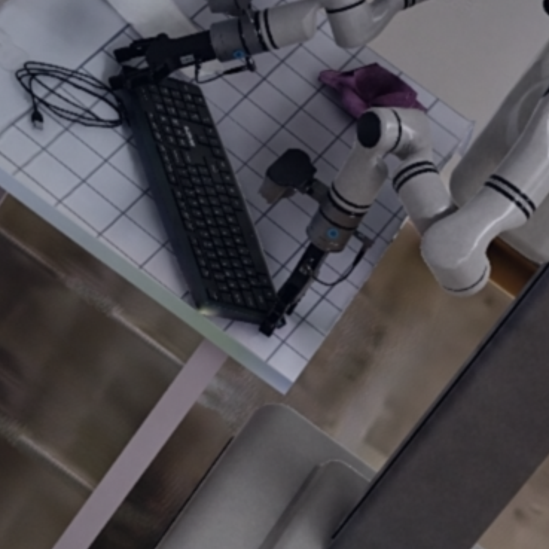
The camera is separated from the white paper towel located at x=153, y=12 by 4.75 metres.
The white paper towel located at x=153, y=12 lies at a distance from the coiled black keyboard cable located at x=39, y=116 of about 0.38 metres.
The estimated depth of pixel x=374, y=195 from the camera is 4.25 metres.
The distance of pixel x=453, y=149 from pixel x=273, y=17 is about 0.52 metres.
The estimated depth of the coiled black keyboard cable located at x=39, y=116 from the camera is 4.44 metres.
